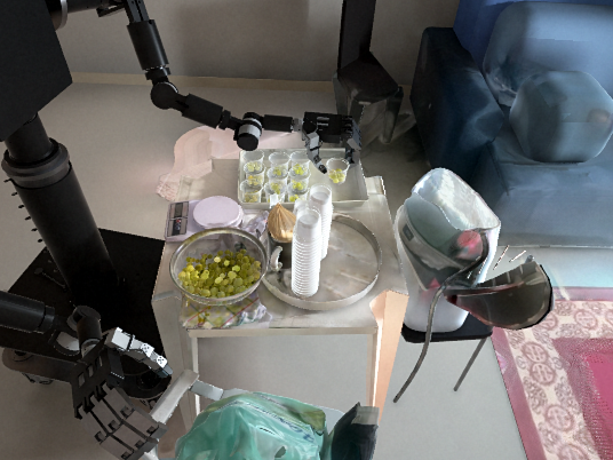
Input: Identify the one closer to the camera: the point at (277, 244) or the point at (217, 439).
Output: point at (217, 439)
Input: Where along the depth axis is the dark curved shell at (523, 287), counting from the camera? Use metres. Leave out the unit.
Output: 1.210
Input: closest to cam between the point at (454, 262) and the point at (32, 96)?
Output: point at (32, 96)
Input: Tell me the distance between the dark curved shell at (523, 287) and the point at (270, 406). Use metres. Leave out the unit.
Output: 0.726
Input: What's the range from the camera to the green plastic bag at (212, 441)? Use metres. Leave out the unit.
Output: 1.095
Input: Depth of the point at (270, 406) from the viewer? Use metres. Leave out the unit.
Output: 1.189
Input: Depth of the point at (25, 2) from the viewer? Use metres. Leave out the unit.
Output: 1.065
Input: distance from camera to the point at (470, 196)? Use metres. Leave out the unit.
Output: 1.470
